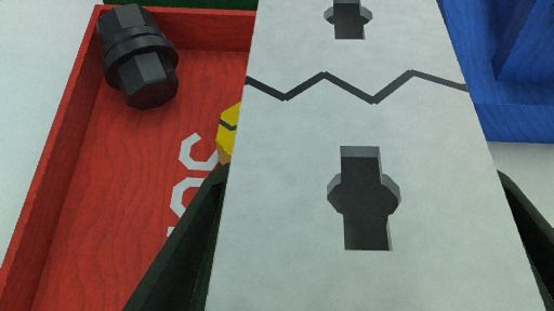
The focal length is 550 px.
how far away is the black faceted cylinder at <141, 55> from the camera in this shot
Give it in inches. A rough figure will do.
10 inches
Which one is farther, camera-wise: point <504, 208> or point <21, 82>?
point <21, 82>
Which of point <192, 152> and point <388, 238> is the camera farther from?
point <192, 152>
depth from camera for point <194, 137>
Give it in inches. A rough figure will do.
11 inches
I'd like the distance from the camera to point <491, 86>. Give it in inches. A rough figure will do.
10 inches
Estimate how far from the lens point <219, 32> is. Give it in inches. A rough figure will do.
12 inches
